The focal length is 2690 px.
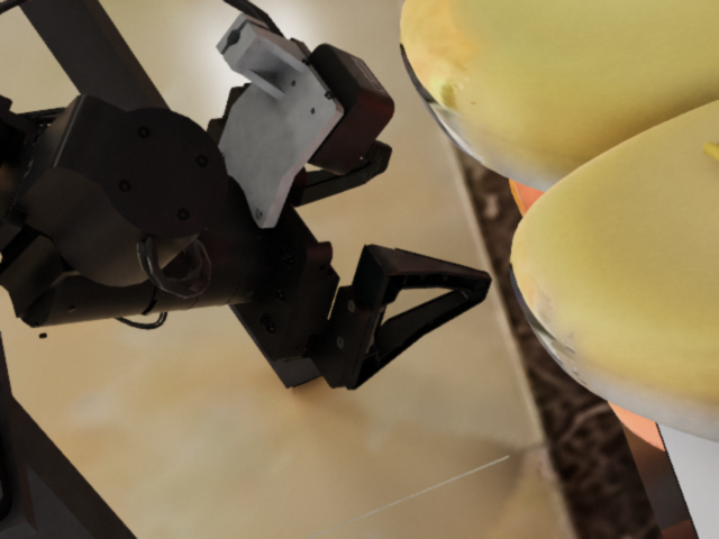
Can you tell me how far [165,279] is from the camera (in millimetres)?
1075

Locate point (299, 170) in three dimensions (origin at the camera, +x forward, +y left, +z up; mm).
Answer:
(1144, 26, 42)

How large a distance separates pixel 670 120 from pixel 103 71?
1.287 metres

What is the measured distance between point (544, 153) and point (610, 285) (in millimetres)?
79

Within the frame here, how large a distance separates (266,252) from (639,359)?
45.4cm

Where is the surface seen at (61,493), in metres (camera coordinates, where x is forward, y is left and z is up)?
(1.384, 0.154, -0.115)

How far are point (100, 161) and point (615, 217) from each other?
362mm

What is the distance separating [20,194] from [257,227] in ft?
0.402

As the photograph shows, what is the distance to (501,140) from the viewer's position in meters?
0.806

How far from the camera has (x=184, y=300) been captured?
45.94 inches

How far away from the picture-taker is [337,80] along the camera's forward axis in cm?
114.5

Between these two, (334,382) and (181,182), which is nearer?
(181,182)

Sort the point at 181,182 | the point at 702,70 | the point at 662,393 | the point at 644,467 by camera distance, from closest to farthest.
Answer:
the point at 662,393
the point at 702,70
the point at 181,182
the point at 644,467

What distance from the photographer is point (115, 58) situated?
2023 millimetres

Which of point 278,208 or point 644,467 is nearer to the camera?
point 278,208

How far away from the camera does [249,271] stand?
1.173m

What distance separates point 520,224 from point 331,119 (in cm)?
37.7

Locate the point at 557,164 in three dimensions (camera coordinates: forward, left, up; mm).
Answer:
(805, -59, 31)

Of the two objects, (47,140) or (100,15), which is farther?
(100,15)

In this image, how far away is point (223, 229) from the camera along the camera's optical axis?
1.163 m

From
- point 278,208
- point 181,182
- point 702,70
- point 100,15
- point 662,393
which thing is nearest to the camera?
point 662,393

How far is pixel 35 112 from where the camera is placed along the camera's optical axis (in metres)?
1.158

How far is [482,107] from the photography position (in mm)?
801
